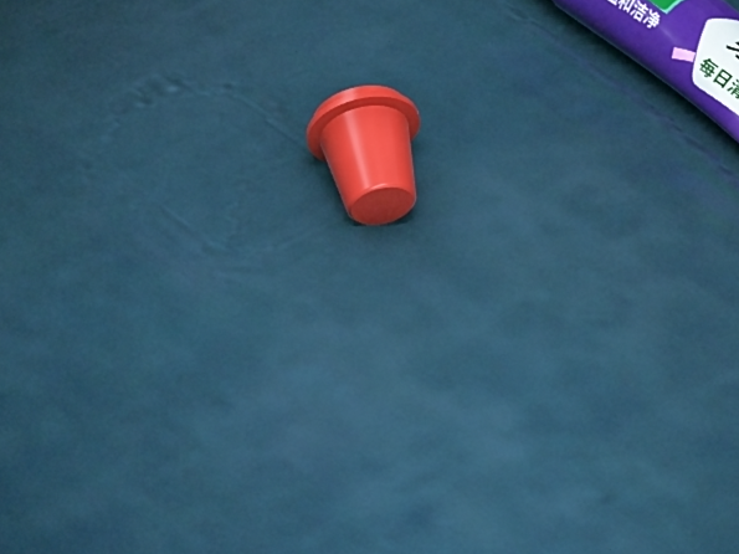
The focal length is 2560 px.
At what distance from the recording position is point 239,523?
650mm

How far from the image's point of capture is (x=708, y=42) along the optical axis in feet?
2.570

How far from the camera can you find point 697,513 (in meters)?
0.668

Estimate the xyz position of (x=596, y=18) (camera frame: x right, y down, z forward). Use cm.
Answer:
(7.1, -8.1, 80.2)

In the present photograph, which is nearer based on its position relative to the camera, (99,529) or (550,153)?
(99,529)

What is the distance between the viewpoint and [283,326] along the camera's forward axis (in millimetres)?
706

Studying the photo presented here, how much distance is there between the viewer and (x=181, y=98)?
30.56 inches

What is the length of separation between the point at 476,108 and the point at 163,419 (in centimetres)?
16.8

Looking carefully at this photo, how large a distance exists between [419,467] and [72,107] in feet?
0.570

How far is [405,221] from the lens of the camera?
74.4 cm

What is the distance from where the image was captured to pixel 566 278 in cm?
73.2

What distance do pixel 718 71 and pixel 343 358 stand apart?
16.3 centimetres

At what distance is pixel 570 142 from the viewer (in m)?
0.779

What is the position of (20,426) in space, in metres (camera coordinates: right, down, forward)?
(-0.091, 0.039, 0.667)

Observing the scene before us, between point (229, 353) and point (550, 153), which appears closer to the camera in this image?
point (229, 353)

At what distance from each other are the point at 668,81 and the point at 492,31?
6.2 centimetres
